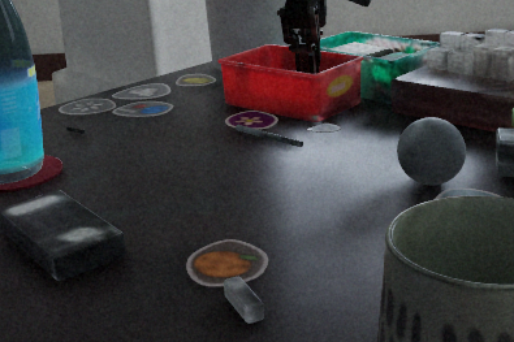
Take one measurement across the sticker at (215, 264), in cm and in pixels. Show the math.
Physical span ≈ 5.7 cm
Endpoints: (187, 270), (266, 255)
Apparent span = sqrt((266 - 187)^2 + (270 - 255)^2) = 80 px
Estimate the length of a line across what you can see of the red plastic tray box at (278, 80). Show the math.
Physical span ≈ 15.8 cm
Endpoints: (222, 73), (360, 91)
Apparent span = sqrt((360 - 222)^2 + (91 - 73)^2) = 139 px
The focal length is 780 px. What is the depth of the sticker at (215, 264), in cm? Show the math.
Distance = focal length * physical span / apparent span = 780 * 5.7 / 80 = 55.6 cm
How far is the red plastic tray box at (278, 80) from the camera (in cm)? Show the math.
Distance = focal length * physical span / apparent span = 780 * 15.8 / 139 = 88.7 cm
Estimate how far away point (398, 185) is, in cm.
66.3
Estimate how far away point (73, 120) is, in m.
0.90
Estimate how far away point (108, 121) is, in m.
0.89
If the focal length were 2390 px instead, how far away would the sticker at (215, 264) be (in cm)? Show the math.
Distance = focal length * physical span / apparent span = 2390 * 5.7 / 80 = 170.3 cm
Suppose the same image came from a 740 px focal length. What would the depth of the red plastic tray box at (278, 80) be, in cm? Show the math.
Distance = focal length * physical span / apparent span = 740 * 15.8 / 139 = 84.1 cm
